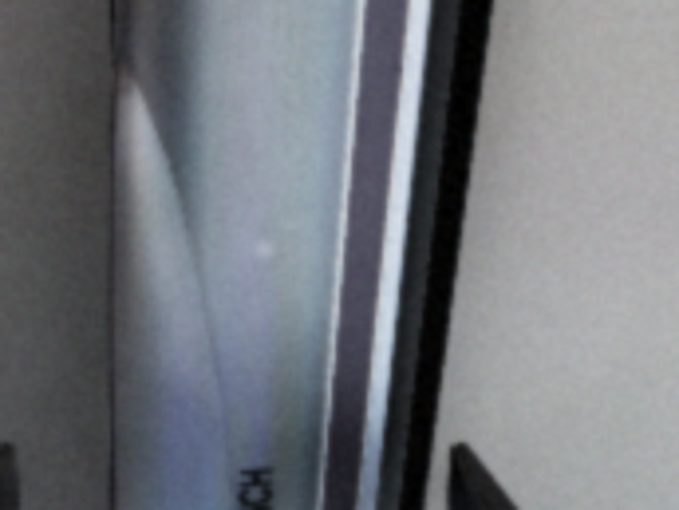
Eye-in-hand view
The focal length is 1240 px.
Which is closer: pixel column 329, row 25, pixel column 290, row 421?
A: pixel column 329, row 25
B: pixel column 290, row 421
A

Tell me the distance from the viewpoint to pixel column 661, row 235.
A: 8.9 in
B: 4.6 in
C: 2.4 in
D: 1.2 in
A

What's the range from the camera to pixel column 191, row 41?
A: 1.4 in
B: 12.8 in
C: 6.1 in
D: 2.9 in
C

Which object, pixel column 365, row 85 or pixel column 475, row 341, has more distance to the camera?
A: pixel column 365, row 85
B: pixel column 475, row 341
B

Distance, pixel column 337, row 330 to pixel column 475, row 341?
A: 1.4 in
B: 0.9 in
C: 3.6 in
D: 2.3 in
D

